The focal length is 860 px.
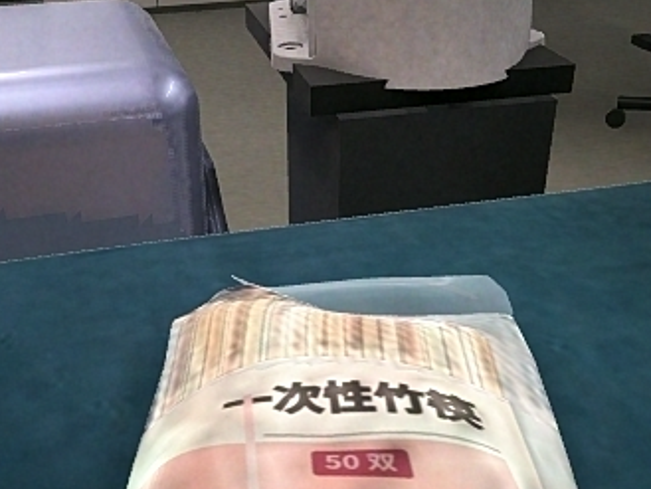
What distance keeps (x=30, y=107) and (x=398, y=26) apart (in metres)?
0.210

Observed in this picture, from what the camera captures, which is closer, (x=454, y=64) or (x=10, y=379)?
(x=10, y=379)

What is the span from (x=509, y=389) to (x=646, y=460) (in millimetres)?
46

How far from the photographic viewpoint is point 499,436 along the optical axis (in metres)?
0.225

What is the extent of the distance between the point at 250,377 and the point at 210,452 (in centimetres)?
3.1

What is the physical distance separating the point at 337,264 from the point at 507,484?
0.506 ft

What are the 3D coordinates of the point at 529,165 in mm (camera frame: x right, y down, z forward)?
(130, -51, 549)

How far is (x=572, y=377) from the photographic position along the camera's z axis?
0.287m

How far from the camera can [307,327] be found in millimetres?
252

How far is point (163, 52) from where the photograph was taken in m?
0.518

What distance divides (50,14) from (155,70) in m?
0.140

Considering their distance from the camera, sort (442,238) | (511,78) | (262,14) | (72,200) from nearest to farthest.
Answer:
(442,238), (72,200), (511,78), (262,14)

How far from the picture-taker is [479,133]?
1.731 ft

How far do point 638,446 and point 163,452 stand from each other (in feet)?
0.461

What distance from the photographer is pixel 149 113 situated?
0.479 meters

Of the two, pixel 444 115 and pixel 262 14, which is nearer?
pixel 444 115

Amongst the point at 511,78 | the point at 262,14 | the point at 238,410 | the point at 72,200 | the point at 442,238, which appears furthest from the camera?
the point at 262,14

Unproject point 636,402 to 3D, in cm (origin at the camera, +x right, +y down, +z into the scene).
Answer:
(9.9, 5.1, 27.5)

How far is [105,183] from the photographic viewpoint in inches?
19.23

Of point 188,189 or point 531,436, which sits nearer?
point 531,436

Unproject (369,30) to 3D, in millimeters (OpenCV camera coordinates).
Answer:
(26, -125, 503)

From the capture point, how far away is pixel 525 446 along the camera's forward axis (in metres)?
0.229

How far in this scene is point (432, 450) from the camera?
210 mm
